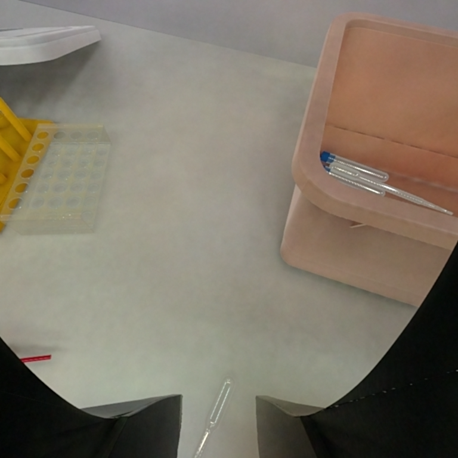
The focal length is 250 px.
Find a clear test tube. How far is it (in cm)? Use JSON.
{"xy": [381, 177], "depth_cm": 30.7}
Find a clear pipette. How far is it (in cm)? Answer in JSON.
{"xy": [218, 405], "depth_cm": 19.1}
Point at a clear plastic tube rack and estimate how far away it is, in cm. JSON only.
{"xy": [66, 139], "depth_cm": 28.3}
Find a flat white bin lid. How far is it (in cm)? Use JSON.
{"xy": [30, 49], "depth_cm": 22.2}
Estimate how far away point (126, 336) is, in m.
0.22
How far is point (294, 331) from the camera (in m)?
0.23
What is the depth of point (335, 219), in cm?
15.2
